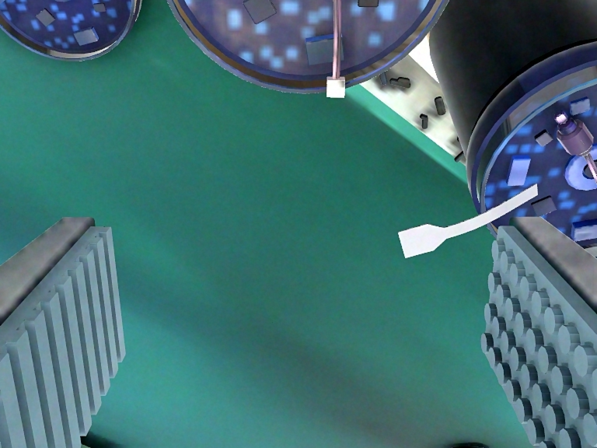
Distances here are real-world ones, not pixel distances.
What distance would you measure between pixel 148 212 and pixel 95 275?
0.274m

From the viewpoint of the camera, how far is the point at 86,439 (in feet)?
1.690

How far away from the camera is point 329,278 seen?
386 mm

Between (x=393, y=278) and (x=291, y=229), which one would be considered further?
(x=393, y=278)

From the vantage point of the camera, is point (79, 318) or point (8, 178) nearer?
point (79, 318)

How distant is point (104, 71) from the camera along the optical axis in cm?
29.3

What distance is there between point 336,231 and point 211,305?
4.06 inches

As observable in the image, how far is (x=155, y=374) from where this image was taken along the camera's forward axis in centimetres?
45.4

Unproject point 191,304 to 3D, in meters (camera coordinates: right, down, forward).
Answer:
(-0.071, 0.053, 0.403)

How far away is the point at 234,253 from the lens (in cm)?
37.2

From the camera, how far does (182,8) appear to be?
0.137 metres

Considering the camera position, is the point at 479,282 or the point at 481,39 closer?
the point at 481,39

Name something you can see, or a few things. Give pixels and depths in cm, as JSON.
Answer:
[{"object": "small white block", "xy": [334, 82], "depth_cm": 13.9}]

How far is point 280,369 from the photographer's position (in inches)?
17.69

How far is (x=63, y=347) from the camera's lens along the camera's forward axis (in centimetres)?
7.2

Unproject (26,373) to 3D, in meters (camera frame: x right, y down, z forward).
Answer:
(-0.028, 0.015, 0.062)

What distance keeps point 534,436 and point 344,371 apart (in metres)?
0.386

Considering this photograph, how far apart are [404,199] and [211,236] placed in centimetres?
11.5
